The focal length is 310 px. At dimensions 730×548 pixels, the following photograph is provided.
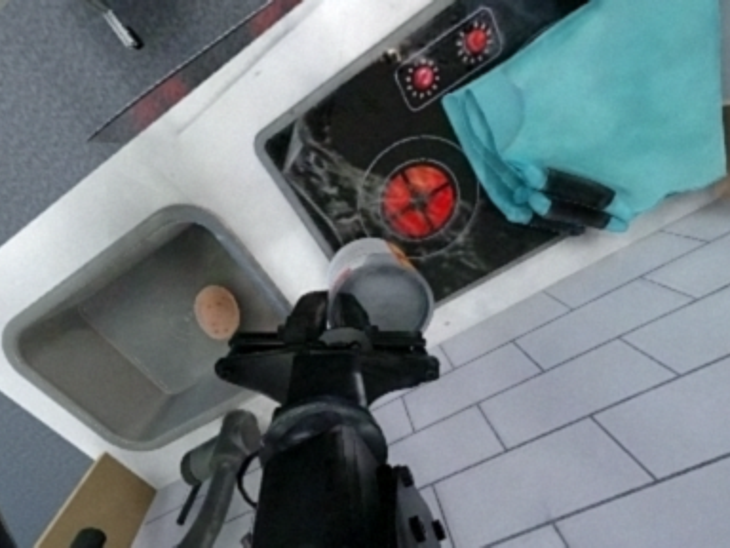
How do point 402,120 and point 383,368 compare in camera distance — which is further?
point 402,120

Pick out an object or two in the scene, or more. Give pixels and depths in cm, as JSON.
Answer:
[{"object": "tap lever", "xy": [192, 482], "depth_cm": 26.3}, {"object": "turquoise folded cloth", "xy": [527, 136], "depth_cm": 22.0}]

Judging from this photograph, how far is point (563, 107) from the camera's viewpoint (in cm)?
21.7

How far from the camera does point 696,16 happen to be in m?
0.213

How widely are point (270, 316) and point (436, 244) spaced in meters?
0.192

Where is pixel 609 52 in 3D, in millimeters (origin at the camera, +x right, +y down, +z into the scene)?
(143, -134, 206)

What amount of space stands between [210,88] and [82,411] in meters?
0.317

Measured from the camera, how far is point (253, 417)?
0.294 metres

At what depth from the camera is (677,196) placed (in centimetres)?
27.7

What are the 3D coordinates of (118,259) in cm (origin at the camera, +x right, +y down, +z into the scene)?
(-19.6, -1.1, 21.7)

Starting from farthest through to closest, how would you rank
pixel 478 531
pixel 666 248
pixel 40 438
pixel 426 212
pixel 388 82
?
pixel 40 438, pixel 666 248, pixel 426 212, pixel 388 82, pixel 478 531

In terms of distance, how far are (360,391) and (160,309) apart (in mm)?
298

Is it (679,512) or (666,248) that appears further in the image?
(666,248)

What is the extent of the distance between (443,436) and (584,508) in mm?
78

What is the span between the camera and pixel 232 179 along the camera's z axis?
0.215 metres

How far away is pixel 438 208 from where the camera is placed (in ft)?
0.801

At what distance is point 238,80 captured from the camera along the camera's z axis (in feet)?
0.635

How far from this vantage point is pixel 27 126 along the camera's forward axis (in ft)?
2.171
